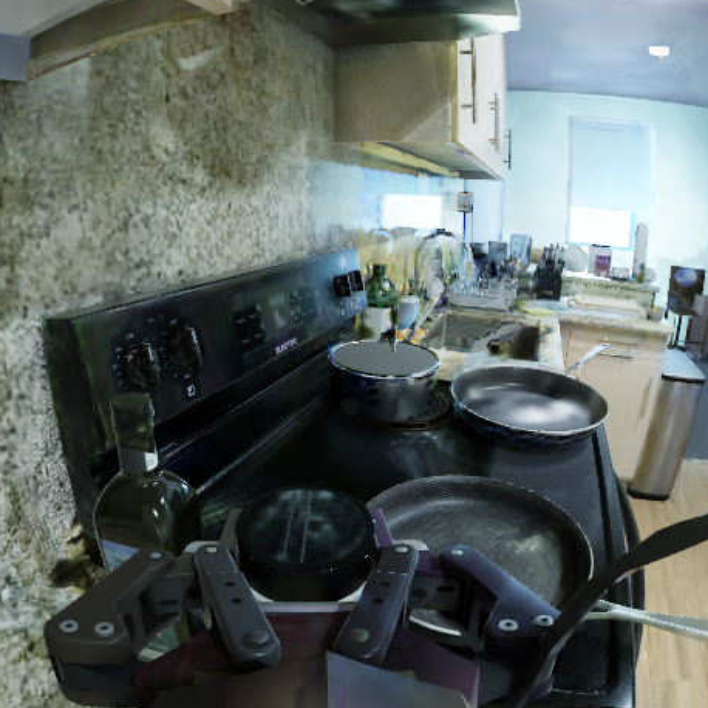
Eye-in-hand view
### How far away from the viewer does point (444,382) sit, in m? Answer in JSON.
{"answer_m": 1.078}

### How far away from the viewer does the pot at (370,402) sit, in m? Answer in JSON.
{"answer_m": 0.849}

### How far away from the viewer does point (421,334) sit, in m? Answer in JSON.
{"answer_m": 1.600}

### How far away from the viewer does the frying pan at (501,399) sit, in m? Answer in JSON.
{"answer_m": 0.974}

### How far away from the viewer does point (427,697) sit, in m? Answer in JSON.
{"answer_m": 0.072}

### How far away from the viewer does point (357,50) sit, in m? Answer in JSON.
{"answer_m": 0.953}

